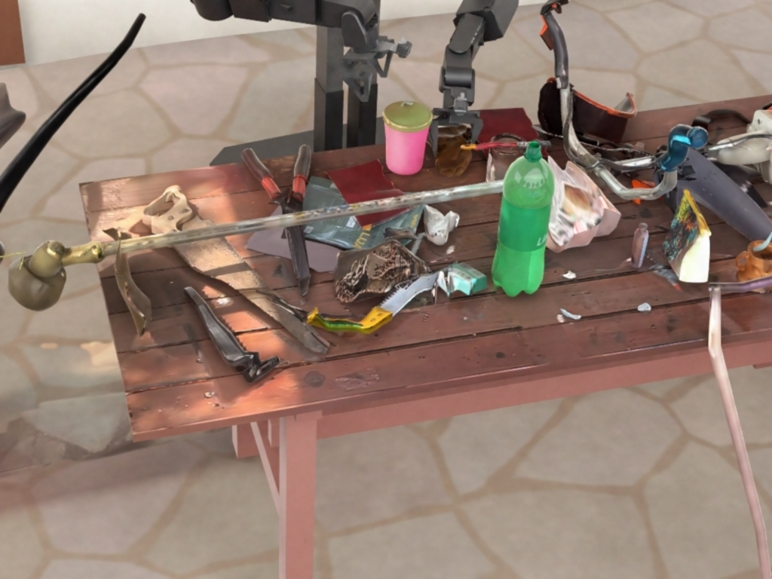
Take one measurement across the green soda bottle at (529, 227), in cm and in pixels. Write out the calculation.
Real size ≈ 9.5 cm
Edges: (499, 224), (548, 230)
Apparent size = √((548 - 499)² + (230 - 224)²) = 49 px
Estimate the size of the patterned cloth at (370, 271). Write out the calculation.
Real size ≈ 17.9 cm
Edges: (334, 280), (421, 259)
Apparent size = √((421 - 334)² + (280 - 259)²) = 89 px
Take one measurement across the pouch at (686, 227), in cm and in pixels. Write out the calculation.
Real size ≈ 18.4 cm
Edges: (683, 281), (689, 192)
Apparent size = √((689 - 683)² + (281 - 192)²) = 89 px
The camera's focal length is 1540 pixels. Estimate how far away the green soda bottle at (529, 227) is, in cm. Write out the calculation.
Distance = focal length × real size / apparent size = 1540 × 9.5 / 49 = 298.6 cm
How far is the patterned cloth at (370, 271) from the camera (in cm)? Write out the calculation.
Distance = focal length × real size / apparent size = 1540 × 17.9 / 89 = 309.7 cm
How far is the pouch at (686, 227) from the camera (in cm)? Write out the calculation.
Distance = focal length × real size / apparent size = 1540 × 18.4 / 89 = 318.4 cm
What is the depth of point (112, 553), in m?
3.54
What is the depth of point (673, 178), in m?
2.90
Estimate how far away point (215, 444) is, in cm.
379.5
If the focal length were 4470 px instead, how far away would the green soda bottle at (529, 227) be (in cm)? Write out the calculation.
Distance = focal length × real size / apparent size = 4470 × 9.5 / 49 = 866.6 cm
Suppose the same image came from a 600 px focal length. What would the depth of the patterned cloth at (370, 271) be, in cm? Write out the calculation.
Distance = focal length × real size / apparent size = 600 × 17.9 / 89 = 120.7 cm
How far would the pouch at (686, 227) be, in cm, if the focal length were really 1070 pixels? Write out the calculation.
Distance = focal length × real size / apparent size = 1070 × 18.4 / 89 = 221.2 cm
